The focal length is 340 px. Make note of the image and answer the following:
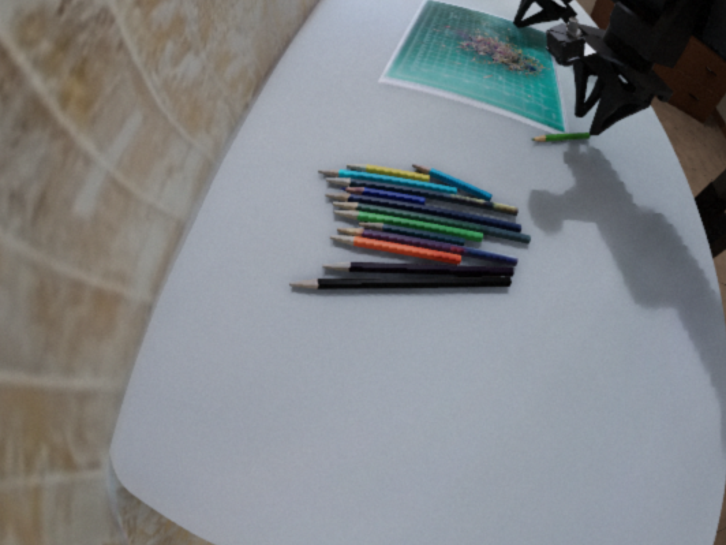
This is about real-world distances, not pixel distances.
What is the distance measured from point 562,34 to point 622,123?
0.256 metres

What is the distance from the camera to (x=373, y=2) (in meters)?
0.460

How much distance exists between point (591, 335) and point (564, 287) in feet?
0.151

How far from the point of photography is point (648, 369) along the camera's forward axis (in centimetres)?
22.0

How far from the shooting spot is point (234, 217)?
0.271 m

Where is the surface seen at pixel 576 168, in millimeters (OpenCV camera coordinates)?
(228, -109, 305)

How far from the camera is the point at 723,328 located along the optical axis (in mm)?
232

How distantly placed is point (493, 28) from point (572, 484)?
0.599 meters

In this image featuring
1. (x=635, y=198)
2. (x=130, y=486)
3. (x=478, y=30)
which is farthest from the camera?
(x=478, y=30)

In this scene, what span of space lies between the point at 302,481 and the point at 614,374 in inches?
9.86

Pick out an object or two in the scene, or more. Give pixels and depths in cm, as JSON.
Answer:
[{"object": "green cutting mat", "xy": [440, 73], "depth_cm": 35.9}, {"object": "dark green pencil", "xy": [396, 213], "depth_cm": 26.6}, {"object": "black pencil", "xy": [385, 283], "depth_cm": 24.1}, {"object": "orange pencil", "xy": [396, 246], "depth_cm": 25.3}]

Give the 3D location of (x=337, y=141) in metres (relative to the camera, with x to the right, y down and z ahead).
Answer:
(-0.023, -0.124, 0.308)

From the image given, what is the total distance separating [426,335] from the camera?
0.767ft

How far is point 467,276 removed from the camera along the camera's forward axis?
0.252 meters

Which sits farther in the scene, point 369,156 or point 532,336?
point 369,156

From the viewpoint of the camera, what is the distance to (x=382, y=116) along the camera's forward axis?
1.061ft

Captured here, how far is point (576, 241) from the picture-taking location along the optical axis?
268 mm

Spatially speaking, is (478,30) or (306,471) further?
(478,30)
